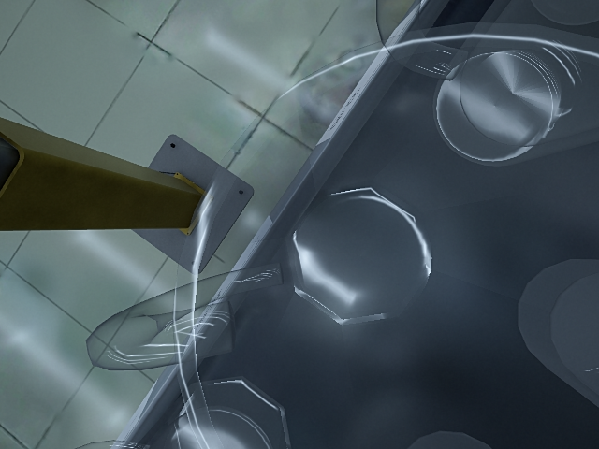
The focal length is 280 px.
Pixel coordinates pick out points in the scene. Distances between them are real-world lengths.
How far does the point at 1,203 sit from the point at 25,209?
0.042m

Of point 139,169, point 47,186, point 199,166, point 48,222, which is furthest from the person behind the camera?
point 199,166

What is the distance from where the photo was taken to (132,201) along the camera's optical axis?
2.233 ft

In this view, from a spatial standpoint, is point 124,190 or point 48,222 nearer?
point 48,222

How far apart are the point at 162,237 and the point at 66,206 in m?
0.626

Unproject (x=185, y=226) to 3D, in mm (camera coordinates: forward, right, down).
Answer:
(1061, -548, 10)

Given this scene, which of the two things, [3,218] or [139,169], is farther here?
[139,169]

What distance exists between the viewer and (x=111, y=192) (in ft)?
1.956

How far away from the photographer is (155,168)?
3.637ft

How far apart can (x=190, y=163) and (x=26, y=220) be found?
708mm

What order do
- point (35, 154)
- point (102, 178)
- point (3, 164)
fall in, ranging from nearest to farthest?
point (3, 164) < point (35, 154) < point (102, 178)

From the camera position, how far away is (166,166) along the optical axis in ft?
3.638

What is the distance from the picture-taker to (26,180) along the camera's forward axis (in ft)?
1.346

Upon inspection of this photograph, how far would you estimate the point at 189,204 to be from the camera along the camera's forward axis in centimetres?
97.8

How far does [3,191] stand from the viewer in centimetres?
38.9

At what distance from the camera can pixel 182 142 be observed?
111.1 centimetres

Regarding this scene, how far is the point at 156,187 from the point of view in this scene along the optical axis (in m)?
0.746

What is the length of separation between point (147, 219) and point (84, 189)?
274 mm

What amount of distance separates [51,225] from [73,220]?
0.044m

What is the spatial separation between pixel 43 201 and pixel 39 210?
0.019 m

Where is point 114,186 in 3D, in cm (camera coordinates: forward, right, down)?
(59.4, -48.0, -8.8)

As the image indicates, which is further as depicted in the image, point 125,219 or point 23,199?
point 125,219

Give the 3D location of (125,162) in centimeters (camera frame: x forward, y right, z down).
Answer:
(74.6, -56.7, -18.0)
